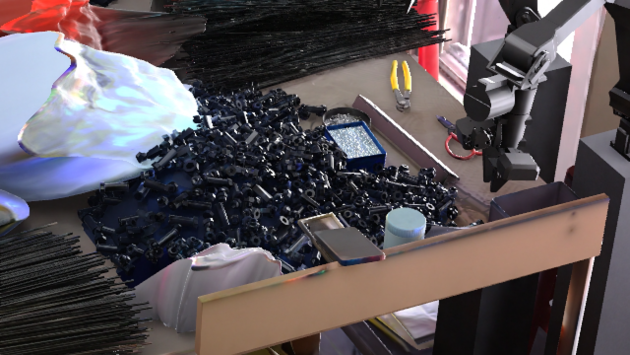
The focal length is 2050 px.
Seen from the camera, point (291, 109) lies at a depth of 3.69 metres.
The distance from the camera to point (154, 187) is 3.30 metres.
Measured in 3D, the distance from point (125, 329) to point (338, 50) is 1.02 metres.
The nearer to the camera, of point (262, 48) and point (125, 329), is point (125, 329).
The camera is separated from point (338, 50) by 3.87 metres.
Point (109, 15) sits 3.79 metres from the camera.
